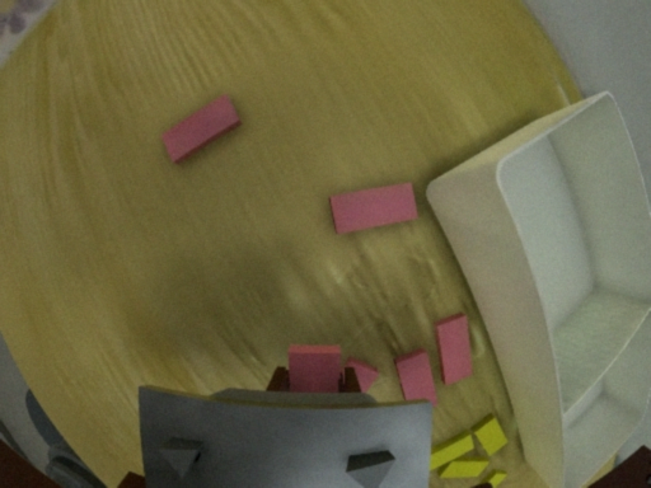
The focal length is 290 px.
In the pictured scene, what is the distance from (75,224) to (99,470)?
0.265 meters

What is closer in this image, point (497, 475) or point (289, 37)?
point (289, 37)

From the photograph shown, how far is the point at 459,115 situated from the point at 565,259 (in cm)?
13.2

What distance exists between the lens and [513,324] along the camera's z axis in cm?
12.1

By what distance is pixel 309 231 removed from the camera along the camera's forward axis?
15.4 cm

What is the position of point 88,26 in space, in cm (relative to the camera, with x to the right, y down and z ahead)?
(-20.7, -19.1, 13.3)

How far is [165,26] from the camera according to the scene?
13.9 centimetres

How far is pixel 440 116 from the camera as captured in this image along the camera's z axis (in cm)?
15.2

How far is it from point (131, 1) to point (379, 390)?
1.158 feet

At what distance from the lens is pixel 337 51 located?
146 millimetres

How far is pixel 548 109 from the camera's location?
0.153 meters

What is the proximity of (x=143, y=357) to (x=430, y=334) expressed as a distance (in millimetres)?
190

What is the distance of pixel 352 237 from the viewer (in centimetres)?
15.5

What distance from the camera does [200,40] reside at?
0.142m

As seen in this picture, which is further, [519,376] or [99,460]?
[99,460]

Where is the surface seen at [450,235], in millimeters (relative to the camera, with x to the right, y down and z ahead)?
(70, -5, 148)
